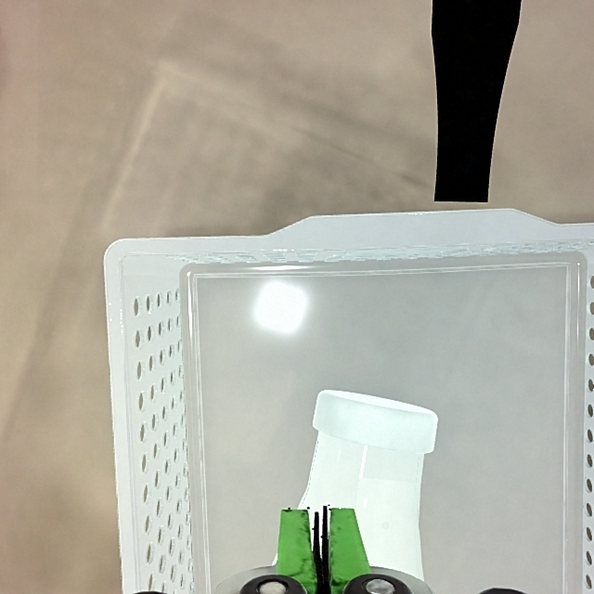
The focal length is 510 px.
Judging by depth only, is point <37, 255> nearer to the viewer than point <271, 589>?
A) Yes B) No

B

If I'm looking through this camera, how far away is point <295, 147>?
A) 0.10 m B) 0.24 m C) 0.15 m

B

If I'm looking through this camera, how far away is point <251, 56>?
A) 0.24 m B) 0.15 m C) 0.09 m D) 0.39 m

A

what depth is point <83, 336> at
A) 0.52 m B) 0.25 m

B

